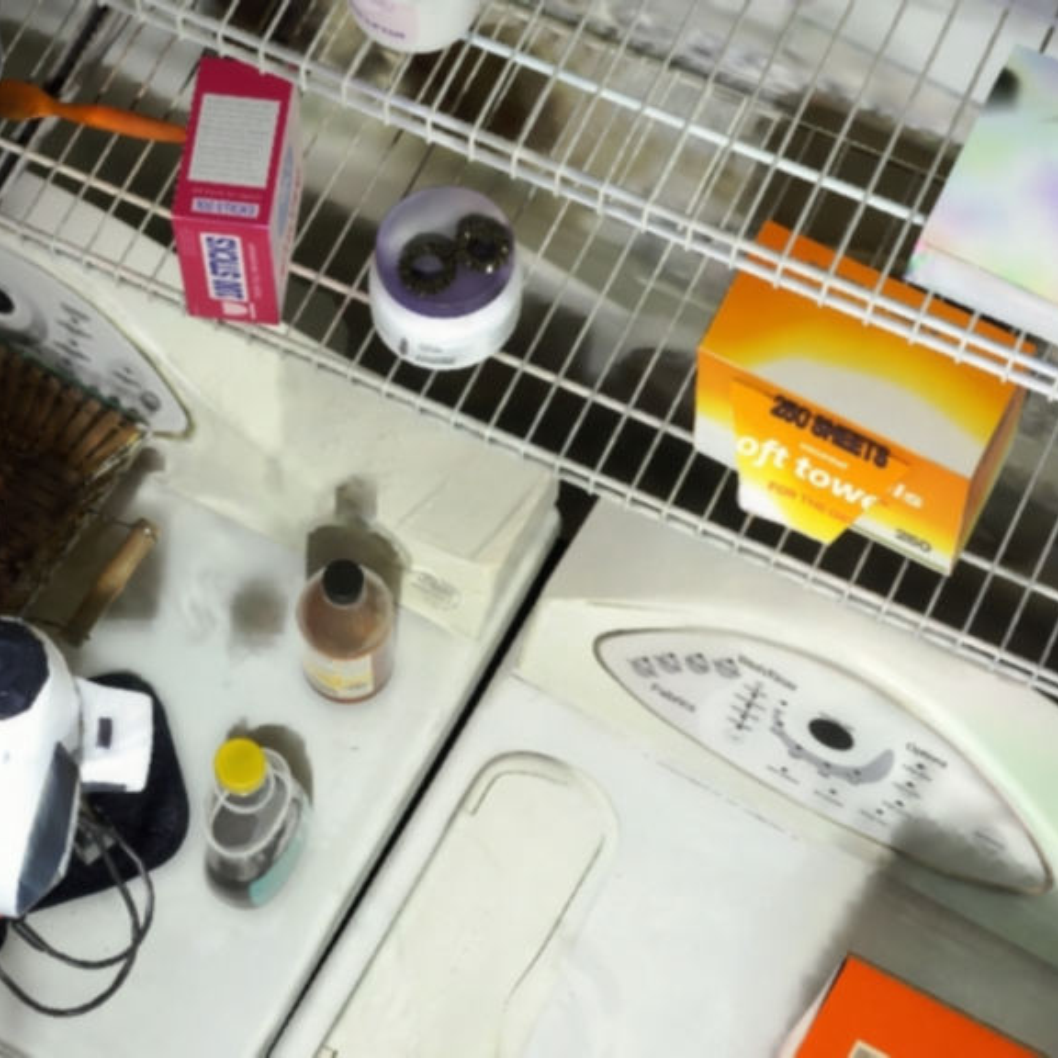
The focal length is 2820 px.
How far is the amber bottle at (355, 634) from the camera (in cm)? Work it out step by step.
Real size ≈ 6.7 cm
Edges: (299, 640), (392, 631)
Size in pixels = √((392 − 299)² + (640 − 631)²) = 93 px
Depth = focal length × real size ÷ size in pixels = 2820 × 6.7 ÷ 93 = 203.2 cm
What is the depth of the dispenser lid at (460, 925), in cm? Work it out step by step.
Real size ≈ 10.1 cm
Edges: (408, 895), (530, 966)
Size in pixels = √((530 − 408)² + (966 − 895)²) = 141 px
Depth = focal length × real size ÷ size in pixels = 2820 × 10.1 ÷ 141 = 202.0 cm
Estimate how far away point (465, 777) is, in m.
2.082
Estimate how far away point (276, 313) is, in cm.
186.9
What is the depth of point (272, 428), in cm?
211.1
